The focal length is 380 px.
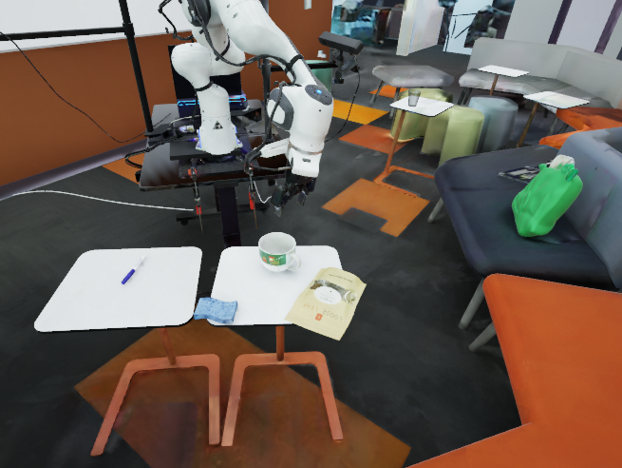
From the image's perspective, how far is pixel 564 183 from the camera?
163.7 cm

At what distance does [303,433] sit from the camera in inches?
56.77

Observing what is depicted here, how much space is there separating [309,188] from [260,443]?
969 mm

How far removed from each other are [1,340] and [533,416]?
213.3cm

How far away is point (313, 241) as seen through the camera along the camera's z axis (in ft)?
8.058

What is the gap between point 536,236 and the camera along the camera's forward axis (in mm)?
1801

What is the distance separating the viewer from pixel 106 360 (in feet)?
5.433

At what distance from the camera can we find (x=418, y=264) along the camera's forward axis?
2.305 metres

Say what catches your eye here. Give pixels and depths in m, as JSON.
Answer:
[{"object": "green bag", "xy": [540, 204], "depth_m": 1.698}, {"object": "table", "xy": [96, 283], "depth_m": 1.153}, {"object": "yellow bag", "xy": [320, 312], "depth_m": 1.081}, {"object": "blue sponge", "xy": [215, 310], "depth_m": 1.059}]

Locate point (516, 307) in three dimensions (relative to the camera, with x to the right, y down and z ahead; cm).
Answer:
(74.0, 26.6, 139.6)

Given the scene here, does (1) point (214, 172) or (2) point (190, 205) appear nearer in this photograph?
(1) point (214, 172)

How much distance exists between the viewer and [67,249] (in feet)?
7.451

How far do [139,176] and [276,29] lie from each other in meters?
0.837

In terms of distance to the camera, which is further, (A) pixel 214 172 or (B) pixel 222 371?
(B) pixel 222 371

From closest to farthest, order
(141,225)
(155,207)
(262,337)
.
(262,337) < (141,225) < (155,207)

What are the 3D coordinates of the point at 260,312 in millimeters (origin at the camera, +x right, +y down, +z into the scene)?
(-145, 224, 1090)

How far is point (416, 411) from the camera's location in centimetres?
153.8

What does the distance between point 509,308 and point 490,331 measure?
1.038ft
